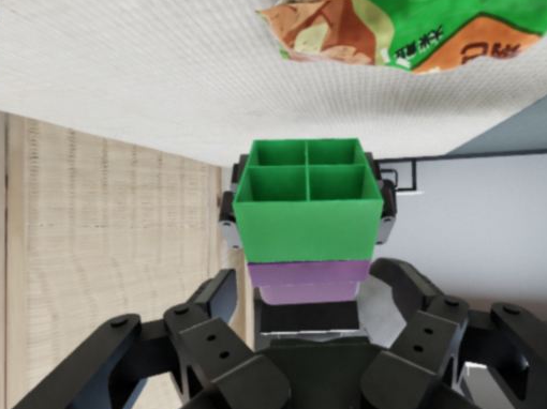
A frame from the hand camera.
### State whether the point at 415,48 appears left or right of the gripper.
Right

### Guess how far the point at 415,48 is from the lens. A rough figure will do.
16 cm

### How far must the end effector travel sideways and vertically to aim directly at the point at 307,320? A rough figure will do.
Left by 0 cm; down by 8 cm

### In camera terms, does the TCP go up or down to point at the point at 415,48?
Up

